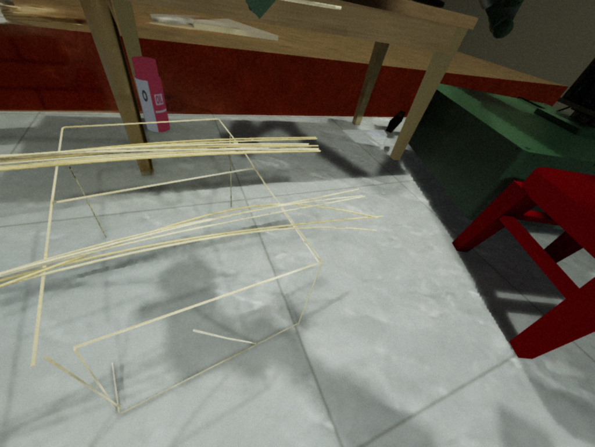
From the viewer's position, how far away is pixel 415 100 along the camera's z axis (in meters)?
0.82

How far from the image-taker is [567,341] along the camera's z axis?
1.338ft

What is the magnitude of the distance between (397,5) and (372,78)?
44.6 cm

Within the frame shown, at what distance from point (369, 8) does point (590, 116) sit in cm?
70.4

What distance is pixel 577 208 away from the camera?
397mm

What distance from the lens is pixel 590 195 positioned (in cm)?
42.5

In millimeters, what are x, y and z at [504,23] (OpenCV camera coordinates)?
(756, -730, 920)

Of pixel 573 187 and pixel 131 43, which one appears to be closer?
pixel 573 187

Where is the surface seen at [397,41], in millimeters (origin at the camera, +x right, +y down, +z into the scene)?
(254, -464, 642)

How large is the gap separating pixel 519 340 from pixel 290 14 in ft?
2.54

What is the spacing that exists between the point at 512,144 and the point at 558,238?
0.29m

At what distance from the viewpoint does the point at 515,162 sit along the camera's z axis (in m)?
0.53

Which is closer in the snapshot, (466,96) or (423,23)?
(423,23)

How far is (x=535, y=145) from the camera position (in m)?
0.55

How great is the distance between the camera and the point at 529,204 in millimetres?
500

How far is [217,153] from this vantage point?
43.1 cm

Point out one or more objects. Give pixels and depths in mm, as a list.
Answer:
- low red stool (556, 326): 402 mm

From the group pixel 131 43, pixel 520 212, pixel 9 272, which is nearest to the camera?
pixel 9 272
